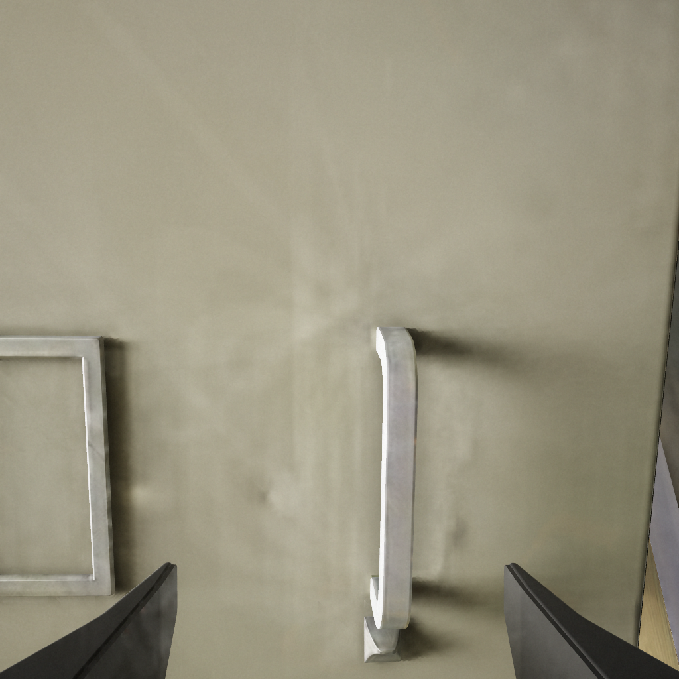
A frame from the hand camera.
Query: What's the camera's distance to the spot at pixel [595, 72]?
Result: 0.200 metres
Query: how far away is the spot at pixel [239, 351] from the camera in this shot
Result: 0.210 metres
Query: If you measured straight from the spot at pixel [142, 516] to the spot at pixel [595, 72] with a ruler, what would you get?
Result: 0.203 metres
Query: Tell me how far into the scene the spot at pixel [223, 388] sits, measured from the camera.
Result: 0.212 metres
